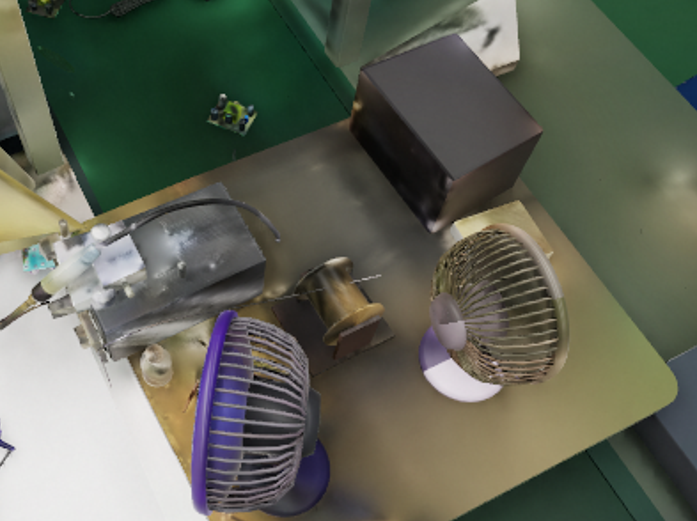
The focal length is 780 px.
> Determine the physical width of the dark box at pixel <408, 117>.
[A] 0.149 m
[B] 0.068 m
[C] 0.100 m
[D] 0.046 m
[A]
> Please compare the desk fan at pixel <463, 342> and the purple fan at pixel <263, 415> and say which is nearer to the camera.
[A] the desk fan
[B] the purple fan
[B]
